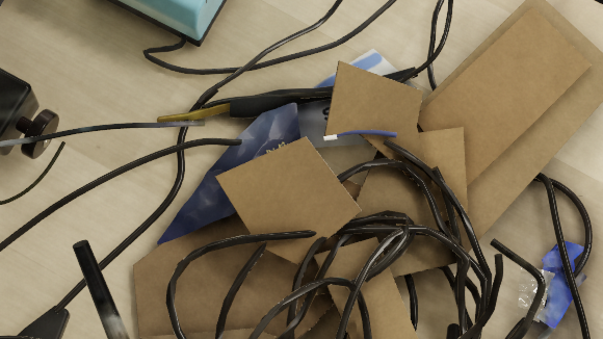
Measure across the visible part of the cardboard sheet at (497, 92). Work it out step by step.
True span ≈ 6.8 cm
Edges: (470, 64), (529, 126)
Span in pixels = √((529 − 470)² + (126 − 64)²) = 86 px
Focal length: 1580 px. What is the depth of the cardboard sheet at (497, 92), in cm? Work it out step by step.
Distance from the camera = focal length × true span ÷ span in pixels = 1580 × 6.8 ÷ 86 = 124.9 cm
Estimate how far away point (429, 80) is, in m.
1.274
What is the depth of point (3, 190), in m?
1.244
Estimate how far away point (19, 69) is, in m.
1.270
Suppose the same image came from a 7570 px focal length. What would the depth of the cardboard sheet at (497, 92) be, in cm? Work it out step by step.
Distance from the camera = focal length × true span ÷ span in pixels = 7570 × 6.8 ÷ 86 = 598.6 cm
